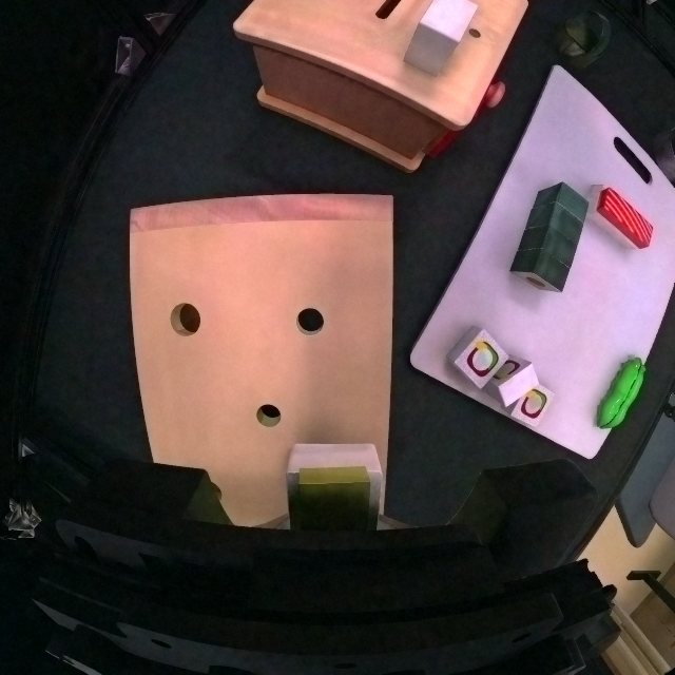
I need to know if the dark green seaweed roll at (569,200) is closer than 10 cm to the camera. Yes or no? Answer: no
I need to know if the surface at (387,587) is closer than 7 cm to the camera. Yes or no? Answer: yes
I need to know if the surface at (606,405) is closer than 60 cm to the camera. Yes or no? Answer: yes
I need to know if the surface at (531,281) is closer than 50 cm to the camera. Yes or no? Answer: yes
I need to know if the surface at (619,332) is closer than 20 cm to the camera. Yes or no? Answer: no
